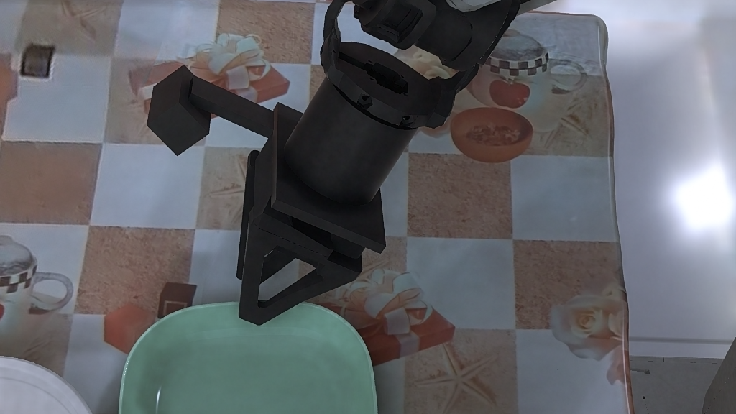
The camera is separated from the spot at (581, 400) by 77.4 cm.
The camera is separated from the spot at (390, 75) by 71.5 cm.
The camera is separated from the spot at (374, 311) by 80.7 cm.
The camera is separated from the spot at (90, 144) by 86.8 cm.
